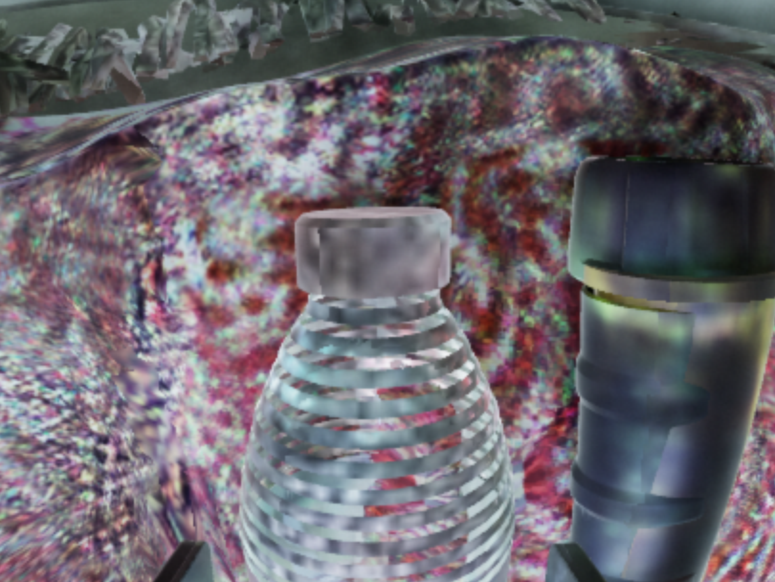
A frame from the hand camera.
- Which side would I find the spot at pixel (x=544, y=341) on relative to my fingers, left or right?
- The answer is right.
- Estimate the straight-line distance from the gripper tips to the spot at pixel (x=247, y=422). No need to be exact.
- approx 5 cm
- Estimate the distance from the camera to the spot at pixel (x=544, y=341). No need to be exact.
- Close to 15 cm.
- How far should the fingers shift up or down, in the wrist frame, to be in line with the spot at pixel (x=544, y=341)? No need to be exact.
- Move 5 cm up.
